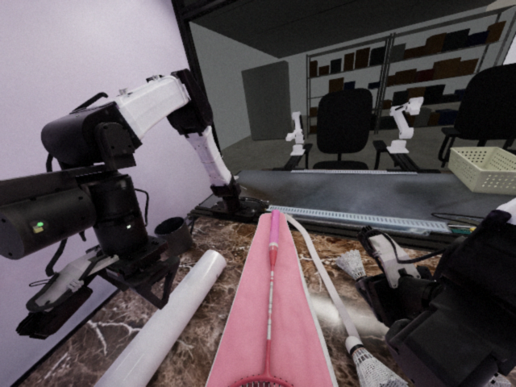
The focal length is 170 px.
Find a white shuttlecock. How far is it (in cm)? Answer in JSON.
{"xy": [355, 264], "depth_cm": 38.7}
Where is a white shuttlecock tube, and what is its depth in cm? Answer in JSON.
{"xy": [151, 346], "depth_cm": 28.9}
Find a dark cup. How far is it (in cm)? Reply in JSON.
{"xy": [179, 235], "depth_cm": 52.4}
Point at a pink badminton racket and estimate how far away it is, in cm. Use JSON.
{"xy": [274, 225], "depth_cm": 51.8}
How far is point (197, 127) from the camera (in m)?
0.423
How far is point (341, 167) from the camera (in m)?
1.645
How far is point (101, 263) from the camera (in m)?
0.221
